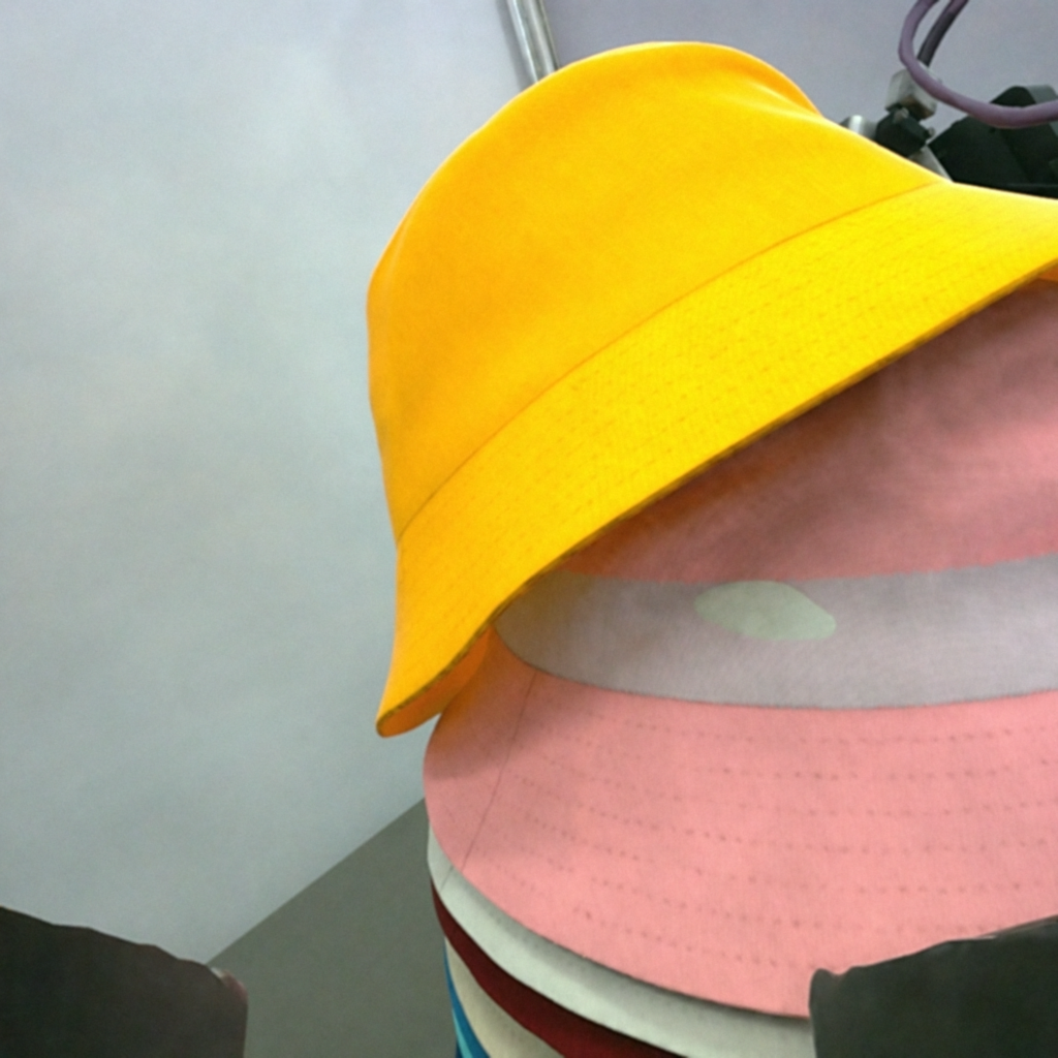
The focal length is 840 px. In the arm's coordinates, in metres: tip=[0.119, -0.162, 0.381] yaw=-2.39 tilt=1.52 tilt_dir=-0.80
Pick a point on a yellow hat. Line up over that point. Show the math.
Yellow hat: at (723, 278)
Spot straight below the gripper: below the picture
Error right in the picture ≈ 0.060 m
Error up in the picture ≈ 0.090 m
Picture right, in the arm's axes = (cos(yaw), sin(yaw)) = (cos(-2.39), sin(-2.39)) = (-0.731, -0.683)
Picture up, in the arm's axes = (-sin(yaw), cos(yaw)) = (0.683, -0.731)
Move = error right × picture right + error up × picture up = 0.060 × (-0.731, -0.683) + 0.090 × (0.683, -0.731) = (0.018, -0.107) m
New position = tip + move = (0.119, -0.162) + (0.018, -0.107) = (0.137, -0.269) m
Length of the move = √(0.018² + (-0.107)²) = 0.109 m
Lined up already (within 0.02 m)? 0.109 ≥ 0.02, so no
